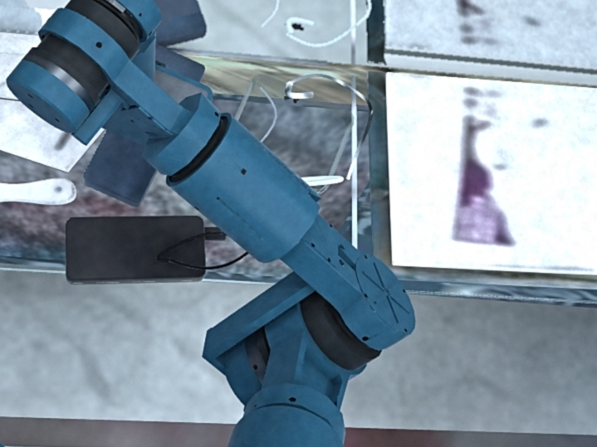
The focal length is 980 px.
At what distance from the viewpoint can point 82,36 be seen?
2.046ft

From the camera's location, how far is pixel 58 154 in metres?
0.999

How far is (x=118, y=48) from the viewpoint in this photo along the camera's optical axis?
63.6 cm

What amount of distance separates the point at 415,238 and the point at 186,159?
0.408m

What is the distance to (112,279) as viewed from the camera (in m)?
0.959

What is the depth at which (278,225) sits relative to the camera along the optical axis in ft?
2.283

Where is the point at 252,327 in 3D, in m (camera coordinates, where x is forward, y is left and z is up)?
(0.777, 0.036, -0.082)

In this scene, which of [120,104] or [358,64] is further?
[358,64]

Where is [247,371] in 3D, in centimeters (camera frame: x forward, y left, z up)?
(79.3, 4.1, -11.9)

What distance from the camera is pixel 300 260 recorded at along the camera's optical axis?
725 mm

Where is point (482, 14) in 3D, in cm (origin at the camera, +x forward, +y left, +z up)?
(98.8, -18.5, 21.0)

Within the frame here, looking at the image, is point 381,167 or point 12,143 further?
point 381,167

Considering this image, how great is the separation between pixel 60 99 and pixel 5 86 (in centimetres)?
41.3

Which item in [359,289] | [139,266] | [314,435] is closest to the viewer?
[314,435]

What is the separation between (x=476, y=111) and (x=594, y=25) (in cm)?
15.0

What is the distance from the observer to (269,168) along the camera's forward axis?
69.1 cm

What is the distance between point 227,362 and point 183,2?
37.4 cm

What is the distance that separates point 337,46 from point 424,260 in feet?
0.812

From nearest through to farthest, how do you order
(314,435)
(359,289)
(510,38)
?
1. (314,435)
2. (359,289)
3. (510,38)

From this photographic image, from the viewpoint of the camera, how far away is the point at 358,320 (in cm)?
74.2

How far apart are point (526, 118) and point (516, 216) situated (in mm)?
117

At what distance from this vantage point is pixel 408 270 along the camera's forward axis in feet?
3.381

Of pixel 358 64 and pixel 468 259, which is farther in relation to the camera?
pixel 358 64
